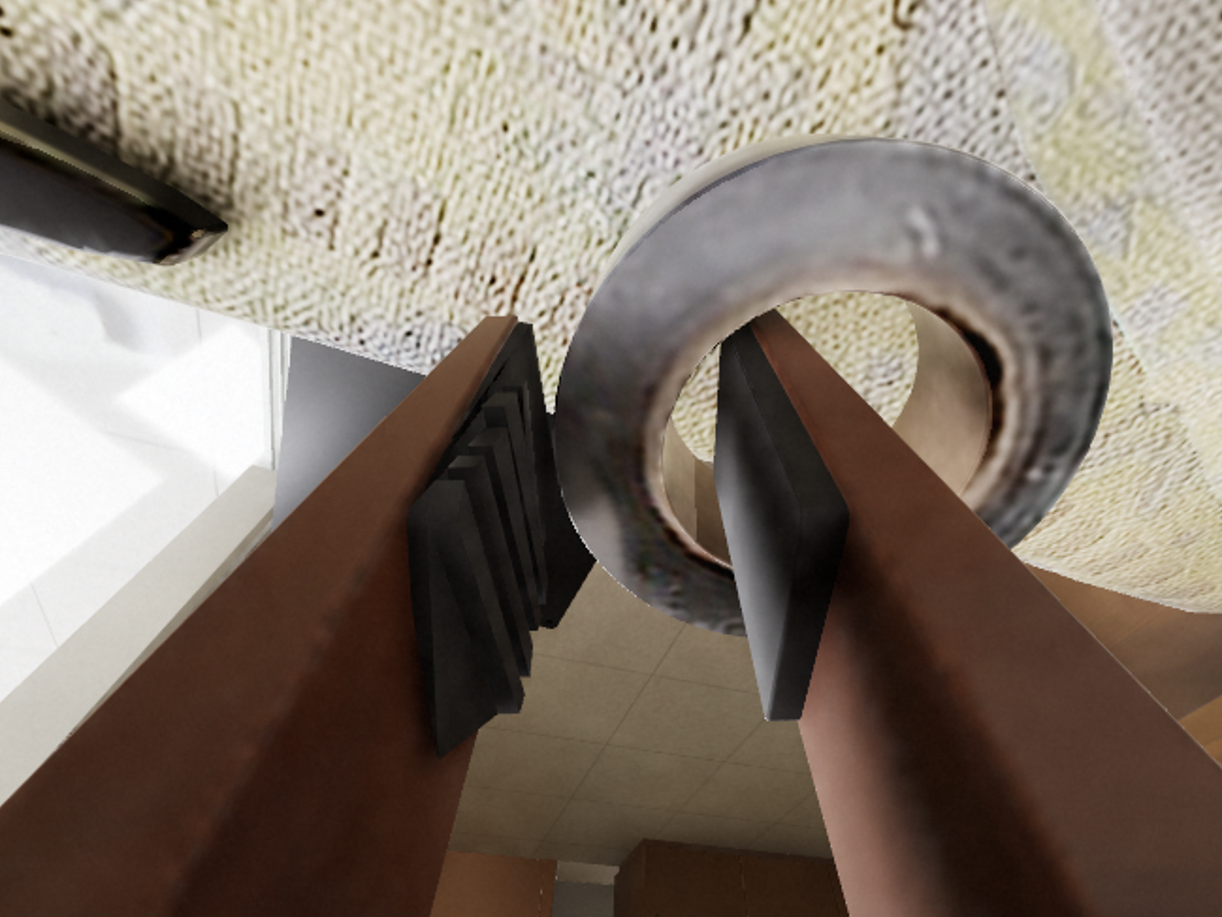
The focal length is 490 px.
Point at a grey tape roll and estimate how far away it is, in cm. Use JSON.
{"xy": [957, 241], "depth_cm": 5.0}
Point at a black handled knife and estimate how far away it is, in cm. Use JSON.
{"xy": [57, 204], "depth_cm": 8.8}
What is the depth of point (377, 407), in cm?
62.0
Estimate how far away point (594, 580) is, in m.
1.382
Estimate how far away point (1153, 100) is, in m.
0.094
